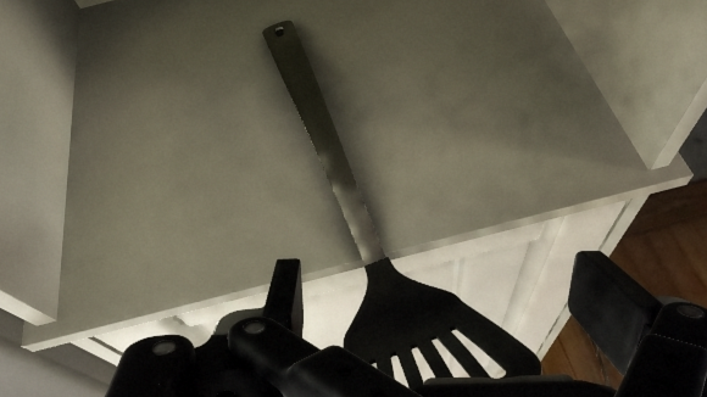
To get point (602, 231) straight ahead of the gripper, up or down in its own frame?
down
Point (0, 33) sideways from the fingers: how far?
left 229 millimetres
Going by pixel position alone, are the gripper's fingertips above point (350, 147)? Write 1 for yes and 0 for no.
0
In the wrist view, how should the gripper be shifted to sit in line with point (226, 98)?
left 106 millimetres / up 30 millimetres
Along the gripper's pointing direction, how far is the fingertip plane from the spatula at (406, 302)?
approx. 82 millimetres
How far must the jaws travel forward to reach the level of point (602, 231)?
approx. 157 millimetres
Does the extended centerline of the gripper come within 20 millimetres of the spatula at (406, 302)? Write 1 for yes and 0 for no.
0
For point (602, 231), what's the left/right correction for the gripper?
right 148 millimetres
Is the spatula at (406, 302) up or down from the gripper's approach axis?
down
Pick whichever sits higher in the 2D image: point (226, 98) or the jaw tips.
point (226, 98)
